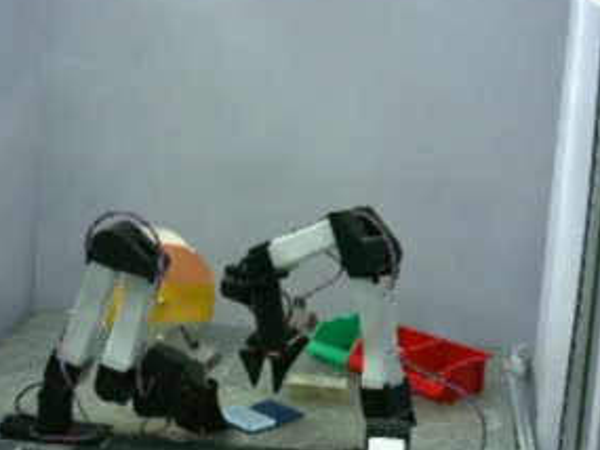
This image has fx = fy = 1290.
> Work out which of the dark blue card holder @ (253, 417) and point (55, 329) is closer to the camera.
the dark blue card holder @ (253, 417)
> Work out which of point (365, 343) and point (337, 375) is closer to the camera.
point (365, 343)
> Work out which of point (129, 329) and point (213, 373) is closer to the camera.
point (129, 329)
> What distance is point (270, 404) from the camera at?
~2.55 m
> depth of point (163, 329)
~2.74 m
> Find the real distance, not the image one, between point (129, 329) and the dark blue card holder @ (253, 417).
~0.34 m
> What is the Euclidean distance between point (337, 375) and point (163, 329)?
~0.38 m
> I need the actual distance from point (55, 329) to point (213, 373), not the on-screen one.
~0.45 m
